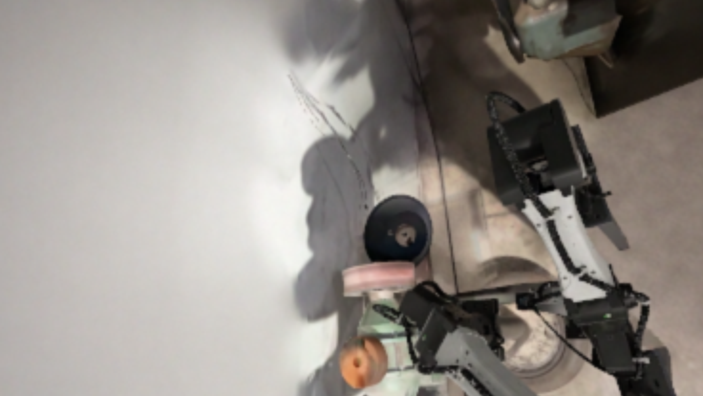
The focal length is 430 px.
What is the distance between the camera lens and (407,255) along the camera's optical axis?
3.382 feet

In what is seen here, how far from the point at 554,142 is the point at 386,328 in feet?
1.65

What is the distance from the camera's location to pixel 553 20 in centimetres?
141.5

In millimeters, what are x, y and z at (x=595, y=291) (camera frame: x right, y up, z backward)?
(313, -120, -530)

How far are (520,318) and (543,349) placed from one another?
0.15 meters

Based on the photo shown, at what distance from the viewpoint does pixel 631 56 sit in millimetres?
1873

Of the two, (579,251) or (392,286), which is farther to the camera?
(392,286)

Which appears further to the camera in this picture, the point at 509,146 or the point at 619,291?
the point at 619,291

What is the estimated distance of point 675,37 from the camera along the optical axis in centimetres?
178.3

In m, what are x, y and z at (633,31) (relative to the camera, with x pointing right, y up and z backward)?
(1.283, 0.756, -1.889)

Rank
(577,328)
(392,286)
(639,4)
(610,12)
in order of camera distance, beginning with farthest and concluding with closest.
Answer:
(639,4), (610,12), (392,286), (577,328)

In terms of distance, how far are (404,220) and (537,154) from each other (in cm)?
56.5

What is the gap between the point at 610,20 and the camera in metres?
1.35

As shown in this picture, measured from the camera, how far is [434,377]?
88.3cm

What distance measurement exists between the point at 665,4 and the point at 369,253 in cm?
184.4

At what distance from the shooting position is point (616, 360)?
57.4 centimetres

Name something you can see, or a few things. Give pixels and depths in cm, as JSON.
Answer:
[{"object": "pink grinding wheel", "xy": [392, 280], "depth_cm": 83.7}, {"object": "dark blue bowl", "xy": [404, 207], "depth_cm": 105.4}]

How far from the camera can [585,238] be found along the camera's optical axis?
0.50m
